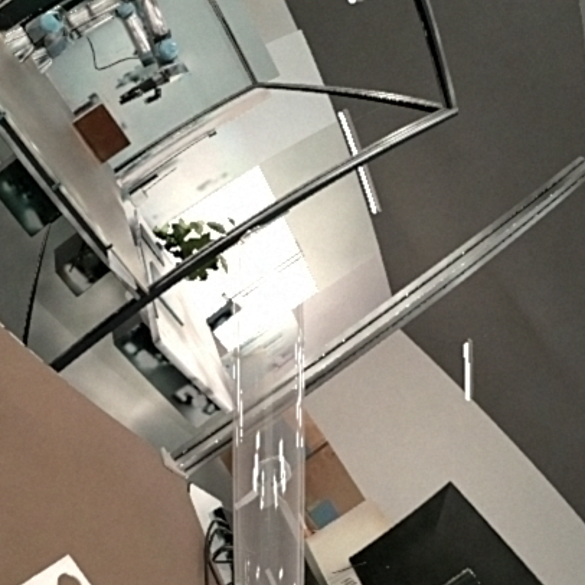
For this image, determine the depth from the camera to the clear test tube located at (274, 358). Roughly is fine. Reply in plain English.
0.09 meters, roughly.
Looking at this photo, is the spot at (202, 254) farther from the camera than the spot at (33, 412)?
yes
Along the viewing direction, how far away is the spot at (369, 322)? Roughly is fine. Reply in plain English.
It's about 0.72 meters away.
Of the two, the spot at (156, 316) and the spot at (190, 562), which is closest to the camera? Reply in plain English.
Going with the spot at (190, 562).
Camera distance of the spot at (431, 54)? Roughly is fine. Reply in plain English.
Looks like 1.18 meters.
